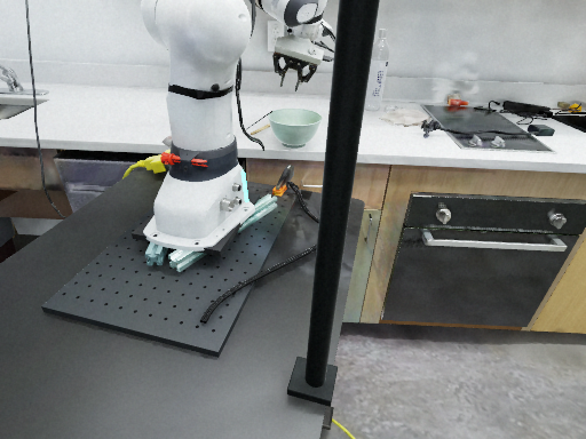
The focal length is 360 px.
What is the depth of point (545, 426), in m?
1.293
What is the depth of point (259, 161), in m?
1.146
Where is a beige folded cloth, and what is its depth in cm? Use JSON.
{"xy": [400, 120], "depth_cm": 132.4}
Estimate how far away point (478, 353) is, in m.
1.542
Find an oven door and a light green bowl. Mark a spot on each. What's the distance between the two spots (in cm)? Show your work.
Oven door: pixel (515, 287), depth ≈ 137.6 cm
Light green bowl: pixel (303, 122), depth ≈ 117.2 cm
Offset in the image plane ≈ 99.1 cm
Depth offset = 137.6 - 117.2 = 20.4 cm
Distance = sqrt(offset in the image plane^2 + depth offset^2) = sqrt(99.1^2 + 20.4^2) = 101.2 cm
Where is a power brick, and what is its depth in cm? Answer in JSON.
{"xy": [529, 110], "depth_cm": 150.4}
